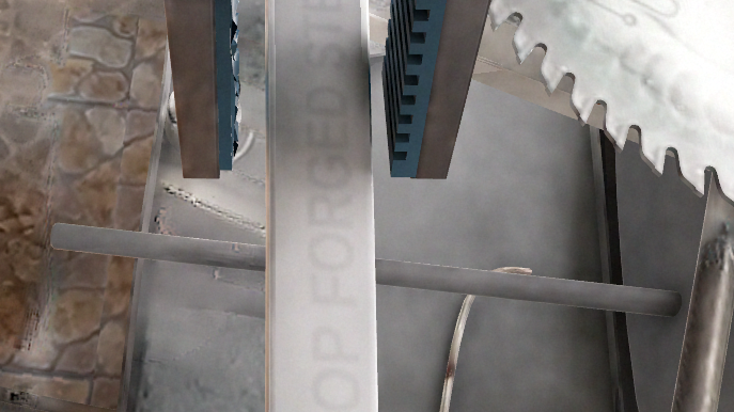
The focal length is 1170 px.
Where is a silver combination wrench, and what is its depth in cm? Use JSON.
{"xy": [318, 358], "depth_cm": 18.0}
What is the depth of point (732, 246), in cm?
30.8
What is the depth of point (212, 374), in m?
0.543
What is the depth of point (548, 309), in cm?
58.0
